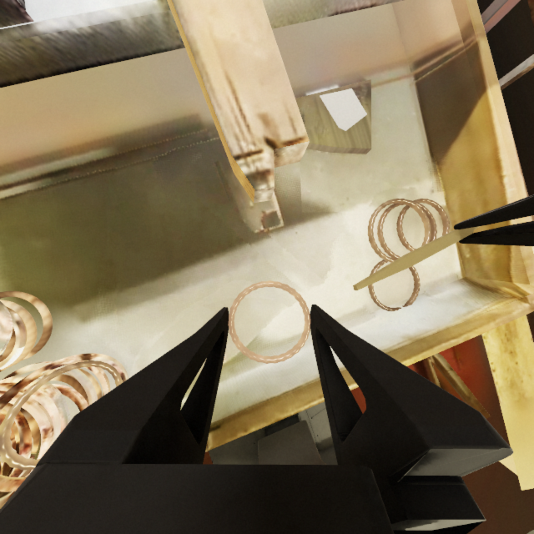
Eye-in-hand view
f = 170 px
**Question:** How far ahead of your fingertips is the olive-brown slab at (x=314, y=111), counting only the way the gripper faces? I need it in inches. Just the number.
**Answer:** 5

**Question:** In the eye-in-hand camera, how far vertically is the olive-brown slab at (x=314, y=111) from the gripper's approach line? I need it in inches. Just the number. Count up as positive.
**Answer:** 5

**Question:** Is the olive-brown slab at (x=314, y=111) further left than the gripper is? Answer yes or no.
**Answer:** No.

